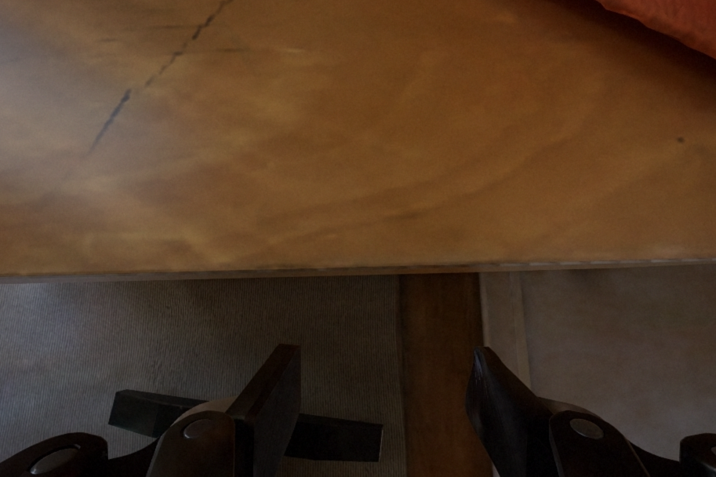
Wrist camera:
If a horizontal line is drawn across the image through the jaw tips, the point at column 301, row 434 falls below it.
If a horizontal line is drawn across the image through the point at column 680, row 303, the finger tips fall below it.
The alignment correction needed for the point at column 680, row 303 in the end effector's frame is 32.4 cm to the right and 3.7 cm down.
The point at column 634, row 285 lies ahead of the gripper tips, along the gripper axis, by 26.9 cm.
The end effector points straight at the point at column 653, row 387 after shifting 32.6 cm to the right and 14.5 cm down.
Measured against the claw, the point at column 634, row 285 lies right.
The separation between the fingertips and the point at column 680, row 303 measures 39.0 cm.
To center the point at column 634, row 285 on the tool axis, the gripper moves 32.4 cm to the right and 3.1 cm down.
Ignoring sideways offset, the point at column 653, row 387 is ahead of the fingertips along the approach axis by 24.4 cm.
